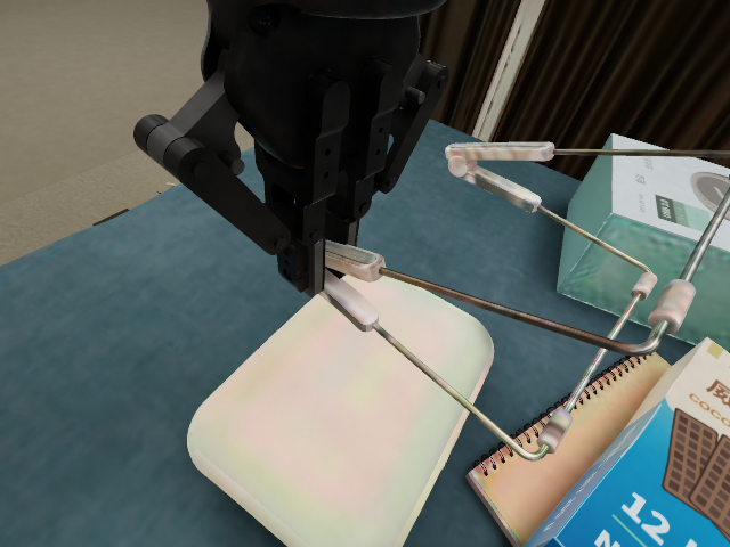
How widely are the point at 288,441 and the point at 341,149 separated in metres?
0.15

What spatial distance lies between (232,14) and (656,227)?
340mm

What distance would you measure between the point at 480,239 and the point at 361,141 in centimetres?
30.3

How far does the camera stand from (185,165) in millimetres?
108

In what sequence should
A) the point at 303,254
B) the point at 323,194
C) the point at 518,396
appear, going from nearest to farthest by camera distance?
1. the point at 323,194
2. the point at 303,254
3. the point at 518,396

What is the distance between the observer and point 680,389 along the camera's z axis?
0.27 m

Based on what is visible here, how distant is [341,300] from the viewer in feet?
0.67

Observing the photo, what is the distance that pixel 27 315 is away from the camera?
30.0 centimetres

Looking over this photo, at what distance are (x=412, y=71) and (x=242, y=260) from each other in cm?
24.6

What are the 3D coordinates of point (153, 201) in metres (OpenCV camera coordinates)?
(-0.210, -0.072, 0.405)

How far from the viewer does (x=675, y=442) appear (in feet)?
0.79

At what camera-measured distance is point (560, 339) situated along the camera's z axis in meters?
0.35

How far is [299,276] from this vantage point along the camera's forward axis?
18.7 centimetres

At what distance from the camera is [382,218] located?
0.43 metres

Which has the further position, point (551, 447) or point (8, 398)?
point (8, 398)

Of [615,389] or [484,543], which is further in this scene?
[615,389]

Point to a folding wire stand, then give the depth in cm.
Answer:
(467, 154), 27.9 cm

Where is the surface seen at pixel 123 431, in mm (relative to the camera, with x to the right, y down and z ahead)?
(-150, 98, 254)
